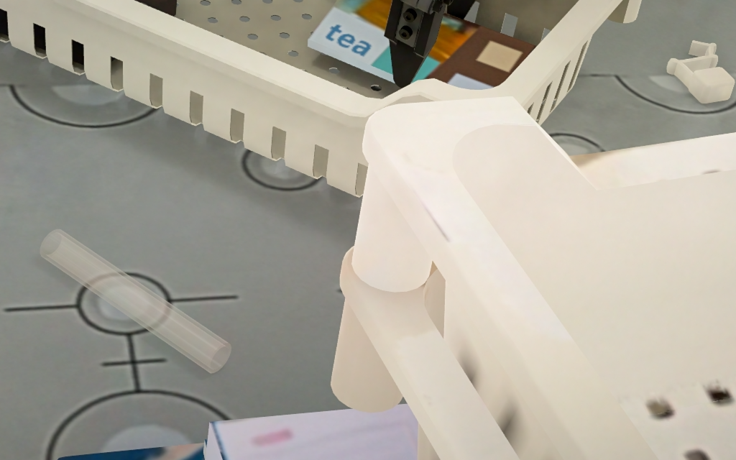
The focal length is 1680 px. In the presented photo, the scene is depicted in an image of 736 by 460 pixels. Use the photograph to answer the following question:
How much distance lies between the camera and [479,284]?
1.051 feet

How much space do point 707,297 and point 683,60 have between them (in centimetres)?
41.7

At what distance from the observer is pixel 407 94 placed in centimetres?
64.1

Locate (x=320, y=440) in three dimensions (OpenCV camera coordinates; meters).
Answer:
(-0.013, 0.059, 0.467)

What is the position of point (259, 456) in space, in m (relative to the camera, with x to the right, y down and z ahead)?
(-0.030, 0.062, 0.459)

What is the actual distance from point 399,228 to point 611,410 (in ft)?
0.266

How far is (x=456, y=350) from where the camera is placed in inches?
14.54

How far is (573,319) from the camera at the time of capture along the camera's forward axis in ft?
1.340

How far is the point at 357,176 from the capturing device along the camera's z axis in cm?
72.5

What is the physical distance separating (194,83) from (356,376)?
1.123ft

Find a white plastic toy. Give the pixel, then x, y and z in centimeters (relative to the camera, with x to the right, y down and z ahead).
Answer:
[704,82], at (16.1, -7.1, 80.3)

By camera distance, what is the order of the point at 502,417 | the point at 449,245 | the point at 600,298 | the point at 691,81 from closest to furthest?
the point at 449,245, the point at 502,417, the point at 600,298, the point at 691,81

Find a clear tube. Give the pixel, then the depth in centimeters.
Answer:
(133,302), 62.6 centimeters

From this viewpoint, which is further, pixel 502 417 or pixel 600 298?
pixel 600 298

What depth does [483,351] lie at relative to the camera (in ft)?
1.163

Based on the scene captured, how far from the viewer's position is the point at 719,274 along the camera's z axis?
421mm

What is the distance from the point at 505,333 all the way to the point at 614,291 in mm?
104

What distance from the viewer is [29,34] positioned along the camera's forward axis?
2.445 feet

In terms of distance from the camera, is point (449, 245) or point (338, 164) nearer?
point (449, 245)
